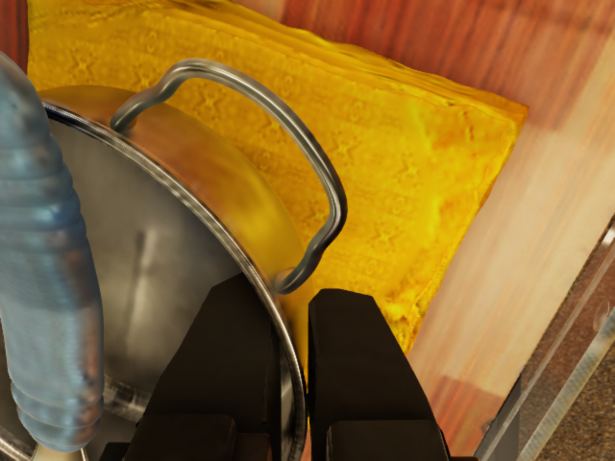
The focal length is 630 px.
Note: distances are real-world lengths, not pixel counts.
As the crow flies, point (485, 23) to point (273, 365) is 7.3 cm.
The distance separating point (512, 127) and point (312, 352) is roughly 5.8 cm.
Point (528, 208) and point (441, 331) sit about 3.9 cm from each other.
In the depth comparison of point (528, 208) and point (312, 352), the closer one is point (312, 352).
